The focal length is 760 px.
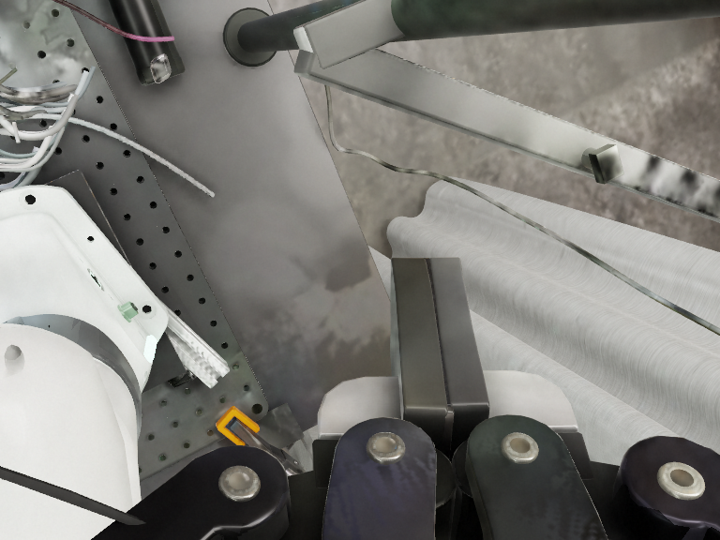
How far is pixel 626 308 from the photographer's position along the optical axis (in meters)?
1.044

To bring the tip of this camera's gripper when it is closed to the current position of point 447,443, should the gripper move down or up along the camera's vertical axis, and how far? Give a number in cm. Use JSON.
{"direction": "down", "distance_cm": 1.7}

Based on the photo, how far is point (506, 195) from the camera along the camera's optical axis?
4.659 feet

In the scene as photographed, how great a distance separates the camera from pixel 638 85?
1794 mm

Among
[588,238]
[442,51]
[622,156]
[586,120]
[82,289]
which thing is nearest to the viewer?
[622,156]

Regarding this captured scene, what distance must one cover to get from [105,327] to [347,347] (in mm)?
283

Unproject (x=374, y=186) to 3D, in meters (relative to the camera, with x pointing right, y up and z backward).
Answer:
(0.032, 0.183, -1.663)

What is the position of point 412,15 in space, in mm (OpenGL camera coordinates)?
(20, 100, -299)

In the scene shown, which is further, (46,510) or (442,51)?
(442,51)

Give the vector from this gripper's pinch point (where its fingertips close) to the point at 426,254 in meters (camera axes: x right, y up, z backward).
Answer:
(0.116, 0.036, -1.328)

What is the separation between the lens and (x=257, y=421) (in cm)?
77.8

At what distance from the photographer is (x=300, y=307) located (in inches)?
30.33

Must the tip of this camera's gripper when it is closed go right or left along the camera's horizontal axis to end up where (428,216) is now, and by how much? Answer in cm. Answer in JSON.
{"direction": "right", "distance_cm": 13.6}

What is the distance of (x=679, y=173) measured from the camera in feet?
1.303

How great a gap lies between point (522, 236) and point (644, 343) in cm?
44.1

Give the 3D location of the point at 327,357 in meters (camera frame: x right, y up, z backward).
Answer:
(-0.034, -0.091, -0.792)

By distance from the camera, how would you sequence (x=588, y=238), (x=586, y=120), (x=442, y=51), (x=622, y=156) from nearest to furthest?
1. (x=622, y=156)
2. (x=588, y=238)
3. (x=442, y=51)
4. (x=586, y=120)

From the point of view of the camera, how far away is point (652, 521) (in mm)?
82

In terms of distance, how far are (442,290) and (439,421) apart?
0.027 meters

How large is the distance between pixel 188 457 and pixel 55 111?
0.355 metres

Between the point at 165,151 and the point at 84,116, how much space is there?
0.076 metres

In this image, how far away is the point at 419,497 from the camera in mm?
85

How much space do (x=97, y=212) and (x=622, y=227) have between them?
0.789m

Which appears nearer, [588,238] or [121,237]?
[121,237]

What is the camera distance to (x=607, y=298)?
3.564 feet

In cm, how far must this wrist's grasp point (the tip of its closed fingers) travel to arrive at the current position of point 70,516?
24.3

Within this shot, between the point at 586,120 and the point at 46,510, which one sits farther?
the point at 586,120
